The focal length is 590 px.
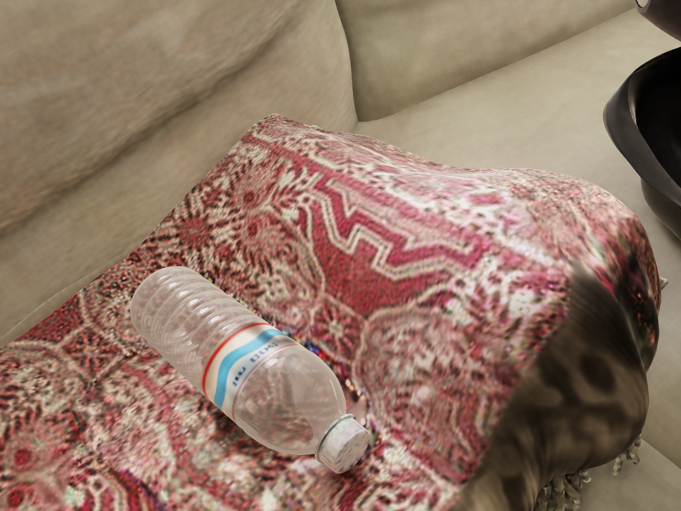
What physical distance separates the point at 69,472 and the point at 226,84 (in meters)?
0.36

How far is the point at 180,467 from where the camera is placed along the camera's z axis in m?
0.35

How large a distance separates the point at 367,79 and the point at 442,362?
0.45 m

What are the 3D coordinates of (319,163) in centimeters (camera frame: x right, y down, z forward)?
(-1.5, -6.6, 42.5)

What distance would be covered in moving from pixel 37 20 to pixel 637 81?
46.9 centimetres

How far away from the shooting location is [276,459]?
347 mm

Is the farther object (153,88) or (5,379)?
(153,88)

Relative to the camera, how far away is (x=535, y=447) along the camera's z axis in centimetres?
33.7

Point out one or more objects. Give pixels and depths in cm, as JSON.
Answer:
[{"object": "clear plastic bottle", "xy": [267, 403], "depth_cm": 32.8}]

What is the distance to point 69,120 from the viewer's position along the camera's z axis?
1.519 feet

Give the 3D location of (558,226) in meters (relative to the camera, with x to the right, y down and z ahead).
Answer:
(0.115, -0.015, 0.313)

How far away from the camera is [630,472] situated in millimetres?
397

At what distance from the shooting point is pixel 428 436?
13.37 inches

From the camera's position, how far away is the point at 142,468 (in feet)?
1.16

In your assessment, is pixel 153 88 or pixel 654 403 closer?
pixel 654 403

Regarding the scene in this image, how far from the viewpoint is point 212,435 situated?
1.184 ft

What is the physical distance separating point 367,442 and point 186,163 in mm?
338
